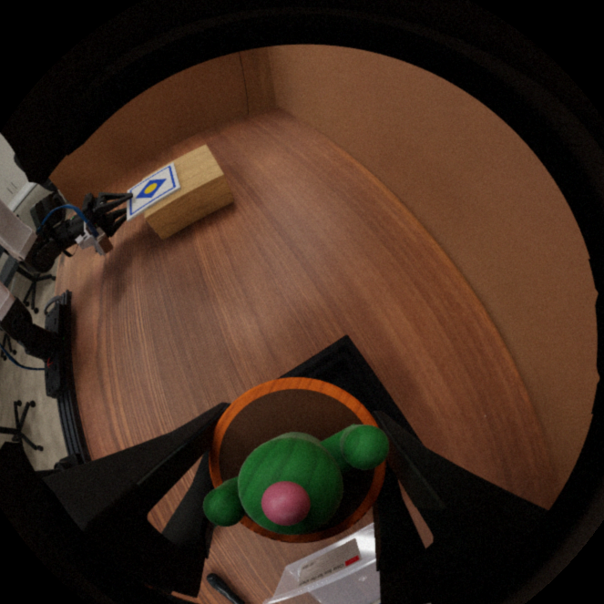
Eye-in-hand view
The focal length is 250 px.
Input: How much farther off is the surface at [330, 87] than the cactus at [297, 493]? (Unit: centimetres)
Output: 36.6 centimetres
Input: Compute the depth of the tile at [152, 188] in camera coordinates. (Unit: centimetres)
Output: 39.4 centimetres
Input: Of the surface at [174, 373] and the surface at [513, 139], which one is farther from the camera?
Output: the surface at [174, 373]
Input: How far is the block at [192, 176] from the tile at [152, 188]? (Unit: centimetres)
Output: 8.9 centimetres
